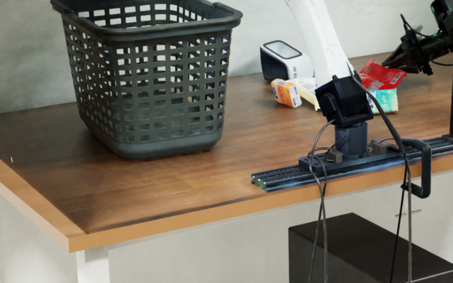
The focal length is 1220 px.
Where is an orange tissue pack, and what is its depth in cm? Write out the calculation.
Location: (288, 90)
Opposite edges: (282, 79), (290, 106)
Size in pixels = √((290 - 282)² + (106 - 79)²) = 28 px
Actual size ≈ 6.6 cm
Depth = focal length × actual size / size in pixels = 1220 × 6.6 / 28 = 287.6 cm
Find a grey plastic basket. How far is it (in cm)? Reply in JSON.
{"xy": [150, 128], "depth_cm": 236.0}
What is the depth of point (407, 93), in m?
2.83
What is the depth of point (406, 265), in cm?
267.5
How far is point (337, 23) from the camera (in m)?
3.15
